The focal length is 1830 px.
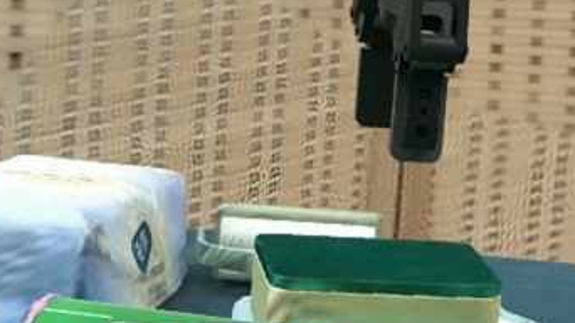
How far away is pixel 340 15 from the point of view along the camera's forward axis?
5.459 feet

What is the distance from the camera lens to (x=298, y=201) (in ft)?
5.461

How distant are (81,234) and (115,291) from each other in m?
0.049

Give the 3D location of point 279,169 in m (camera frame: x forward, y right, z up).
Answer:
(1.641, -0.007, -0.007)

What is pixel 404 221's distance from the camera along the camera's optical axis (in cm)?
173.9

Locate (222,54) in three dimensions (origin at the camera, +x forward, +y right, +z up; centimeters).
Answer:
(157.0, -5.5, 9.1)

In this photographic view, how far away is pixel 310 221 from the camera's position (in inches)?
45.44

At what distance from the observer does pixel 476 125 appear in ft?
5.723

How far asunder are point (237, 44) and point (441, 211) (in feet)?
0.974

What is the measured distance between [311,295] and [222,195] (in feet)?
2.604

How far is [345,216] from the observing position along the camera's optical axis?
1.154 metres

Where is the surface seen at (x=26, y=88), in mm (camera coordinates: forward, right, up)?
(1429, -203, 57)

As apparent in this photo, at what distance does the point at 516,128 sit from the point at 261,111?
0.279m

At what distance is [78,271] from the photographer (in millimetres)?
972

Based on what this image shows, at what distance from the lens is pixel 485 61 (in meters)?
1.735

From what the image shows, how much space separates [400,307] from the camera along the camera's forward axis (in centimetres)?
81.1
